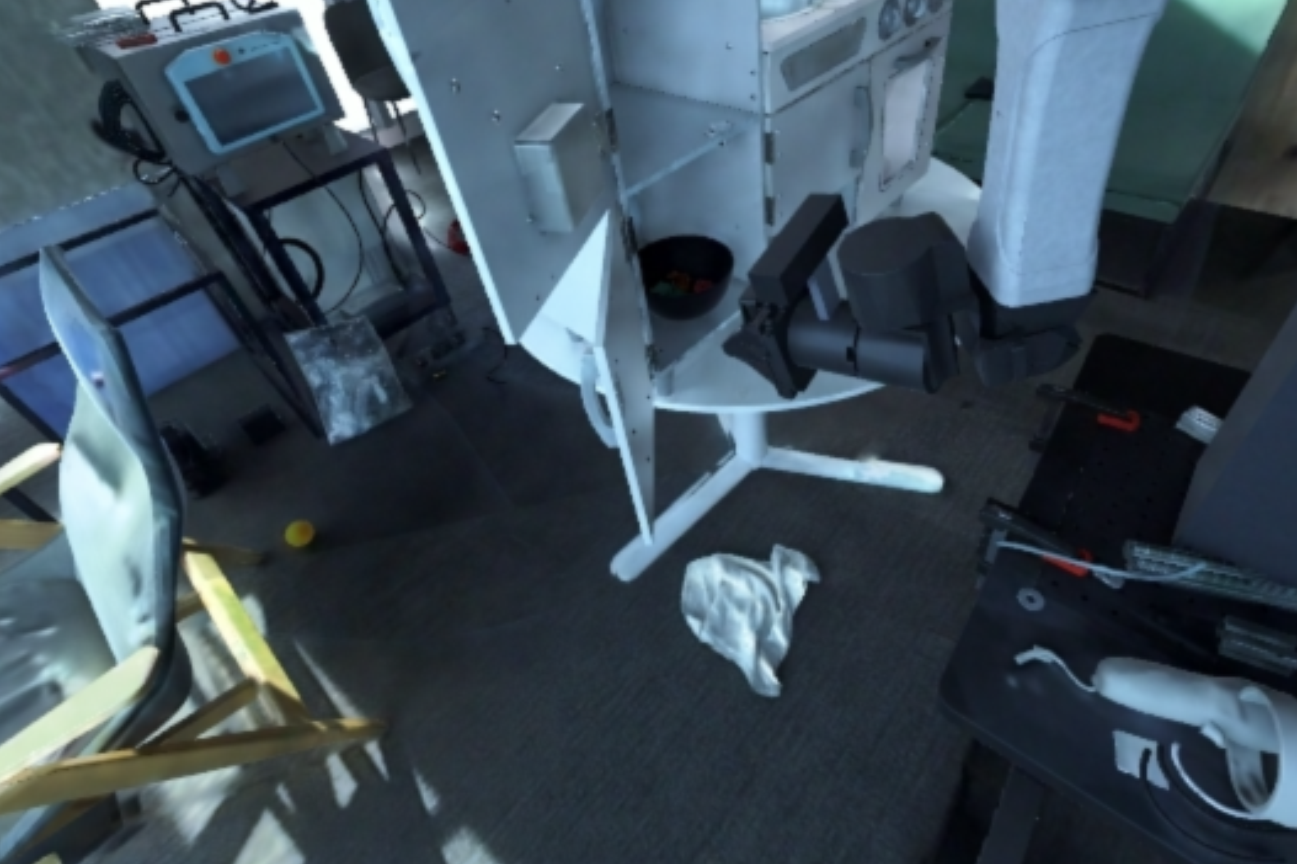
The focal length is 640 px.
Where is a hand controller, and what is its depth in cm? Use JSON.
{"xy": [1278, 720], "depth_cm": 45.4}
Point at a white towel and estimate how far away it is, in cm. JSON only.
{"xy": [734, 587], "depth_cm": 146.3}
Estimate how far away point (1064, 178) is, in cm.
34.5
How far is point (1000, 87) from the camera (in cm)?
34.3
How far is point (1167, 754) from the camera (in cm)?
51.8
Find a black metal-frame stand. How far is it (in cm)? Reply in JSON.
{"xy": [331, 249], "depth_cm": 214.4}
